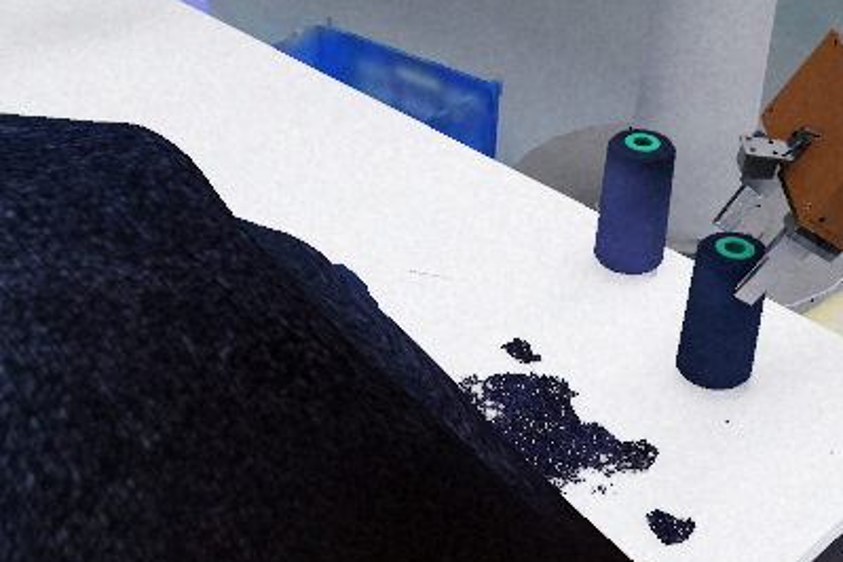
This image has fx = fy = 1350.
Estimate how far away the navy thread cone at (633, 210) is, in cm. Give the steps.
True size ≈ 12.3 cm
Edges: (626, 274), (644, 129)
Apparent size = √((644 - 626)² + (274 - 129)²) = 146 px
Distance = focal length · true size / apparent size = 1350 · 12.3 / 146 = 113.7 cm
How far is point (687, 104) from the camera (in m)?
1.787
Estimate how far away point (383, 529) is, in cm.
66.0
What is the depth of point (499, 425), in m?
1.003
